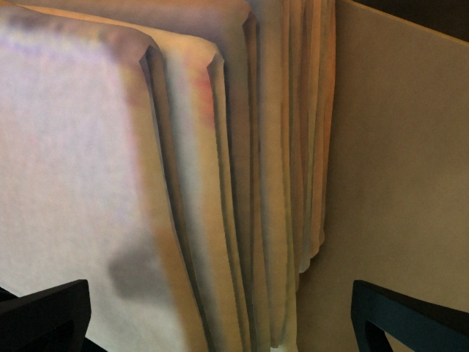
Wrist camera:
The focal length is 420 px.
Along the approach direction, how far is the spot at pixel (437,274) past the fingertips? Answer in inches. Answer: ~2.6 inches.
Tell me if the spot at pixel (270,77) is further right than the fingers. (yes/no) Answer: Yes.
How long is a straight line from the fingertips to the spot at pixel (108,15)? Answer in inches. Answer: ~4.0 inches.
Find the depth of the spot at pixel (270,77). Answer in inches. Answer: ~5.0 inches.
can u tell if the spot at pixel (437,274) is left or right of gripper Answer: Right.
